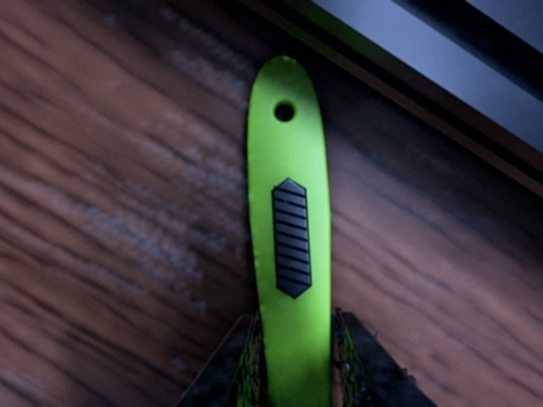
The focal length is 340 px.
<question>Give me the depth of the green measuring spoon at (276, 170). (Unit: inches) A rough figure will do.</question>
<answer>3 inches</answer>
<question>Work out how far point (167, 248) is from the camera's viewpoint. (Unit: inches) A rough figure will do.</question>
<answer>4 inches</answer>
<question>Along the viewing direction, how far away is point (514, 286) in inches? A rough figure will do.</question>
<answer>4 inches</answer>
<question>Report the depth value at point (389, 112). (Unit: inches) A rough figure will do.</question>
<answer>4 inches</answer>
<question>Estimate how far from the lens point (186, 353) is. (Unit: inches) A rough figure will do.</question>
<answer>4 inches</answer>
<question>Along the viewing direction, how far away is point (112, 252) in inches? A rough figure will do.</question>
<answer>4 inches</answer>
